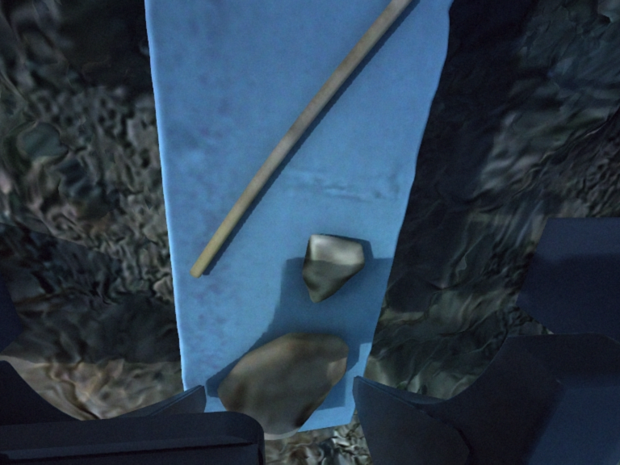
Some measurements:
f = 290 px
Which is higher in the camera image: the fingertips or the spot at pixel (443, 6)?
the spot at pixel (443, 6)
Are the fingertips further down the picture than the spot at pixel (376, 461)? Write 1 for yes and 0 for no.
0
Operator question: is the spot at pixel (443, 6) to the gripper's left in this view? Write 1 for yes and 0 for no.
0
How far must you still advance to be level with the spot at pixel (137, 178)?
18.1cm
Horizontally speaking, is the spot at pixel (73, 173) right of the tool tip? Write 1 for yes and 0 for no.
0
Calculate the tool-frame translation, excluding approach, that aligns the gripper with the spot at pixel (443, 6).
right: 5.9cm, up: 16.0cm
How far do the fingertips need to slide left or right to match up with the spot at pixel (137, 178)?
left: 13.1cm
